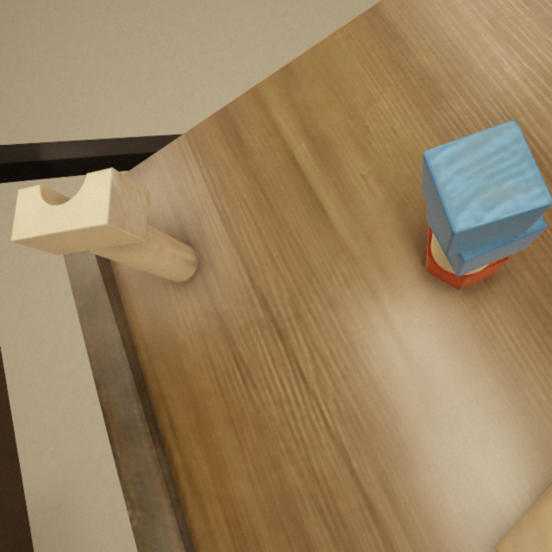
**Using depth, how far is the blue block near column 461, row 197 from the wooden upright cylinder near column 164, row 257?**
Somewhere around 193mm.

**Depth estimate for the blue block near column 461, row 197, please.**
It's roughly 118mm from the lens.

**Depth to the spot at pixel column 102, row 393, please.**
It's roughly 302mm from the lens.

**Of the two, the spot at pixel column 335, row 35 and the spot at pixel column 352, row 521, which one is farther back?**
Probably the spot at pixel column 335, row 35.

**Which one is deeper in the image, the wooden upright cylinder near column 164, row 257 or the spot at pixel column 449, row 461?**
Probably the wooden upright cylinder near column 164, row 257.

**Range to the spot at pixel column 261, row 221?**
Roughly 287mm.

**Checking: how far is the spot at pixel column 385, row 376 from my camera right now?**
Its depth is about 236mm.

